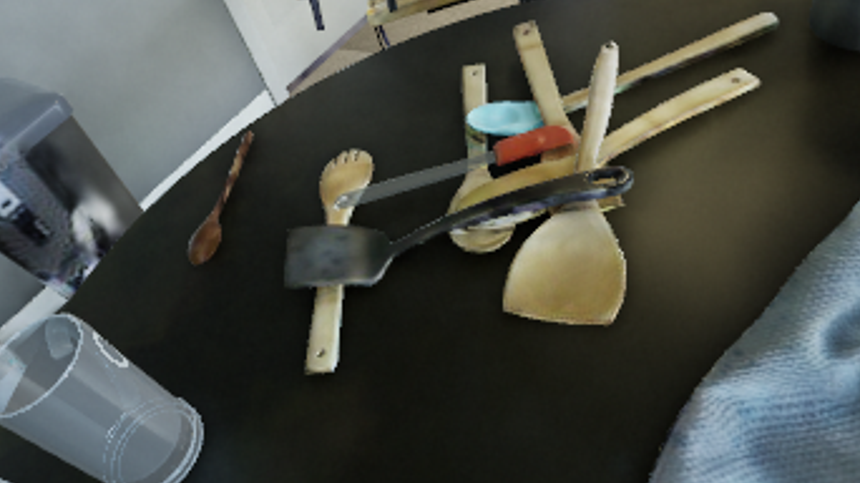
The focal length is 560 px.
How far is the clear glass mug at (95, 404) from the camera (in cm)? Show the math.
Real size ≈ 16.9 cm
Edge pixels: (0, 348), (194, 462)
Size in the image = √((194 − 0)² + (462 − 348)²) = 225 px
Depth = focal length × real size / size in the image = 560 × 16.9 / 225 = 42.1 cm
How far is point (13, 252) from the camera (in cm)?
143.4
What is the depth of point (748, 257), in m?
0.417
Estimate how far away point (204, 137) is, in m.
2.201
